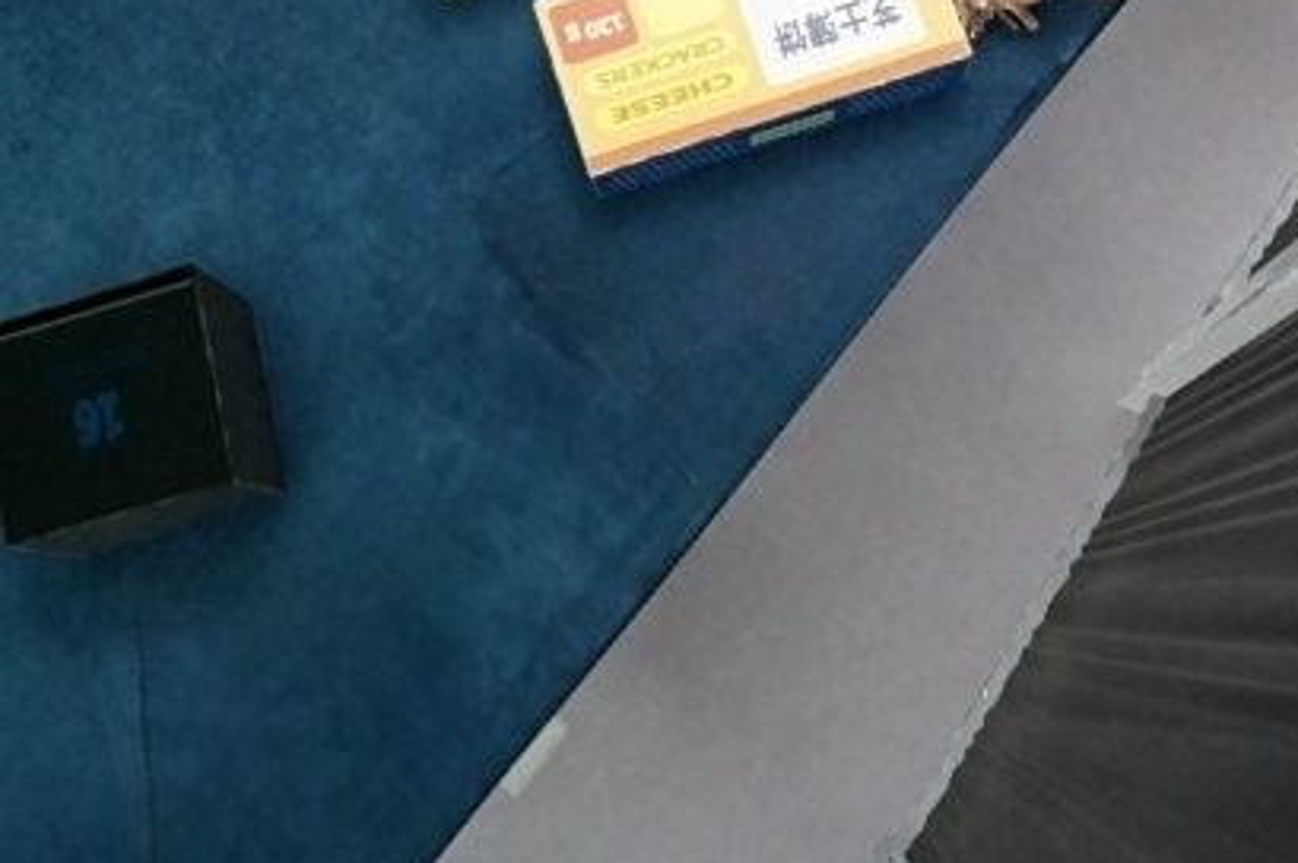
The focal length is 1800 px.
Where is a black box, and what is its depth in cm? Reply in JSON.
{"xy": [128, 388], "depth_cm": 80.4}
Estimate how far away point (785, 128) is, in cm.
90.4
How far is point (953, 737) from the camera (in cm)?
150.5
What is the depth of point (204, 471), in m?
0.797
